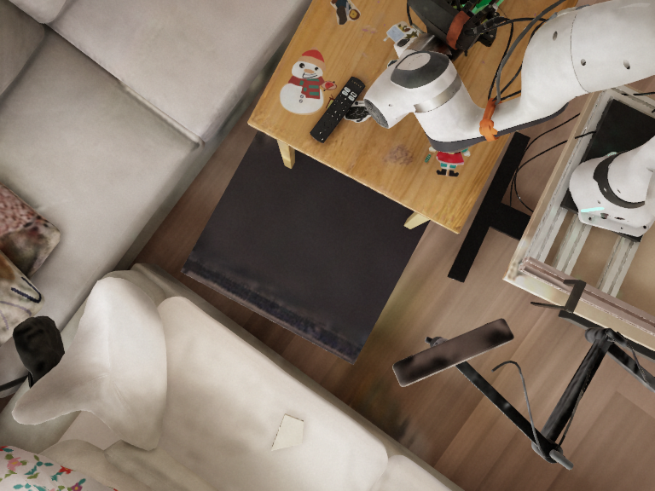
From the camera's point of view, which is nearer: the spot at pixel (76, 361) or the black remote control at pixel (327, 129)? black remote control at pixel (327, 129)
Next: depth of the spot at pixel (482, 101) minus depth of the spot at pixel (411, 62). Report lengths in feet. Leave out the unit. 0.7
What is the depth value of the white pillow at pixel (104, 355), in feet? Leave out the unit. 4.5
Please tell me the depth of the spot at pixel (391, 261) as seen from the camera. Report lengths in feet. Leave out the unit. 5.2
the depth at the spot at pixel (122, 477), in feet? Leave out the unit. 4.6
What depth does the camera see the spot at pixel (111, 405) at, in feet? Leave out the unit. 4.6
I need to know: is the spot at pixel (427, 117) over 6 ft from the camera? (yes/no) No
how far away is the white pillow at pixel (104, 355) from the black remote control at pixel (327, 129)
Report lengths in feet. Leave out the unit. 2.8
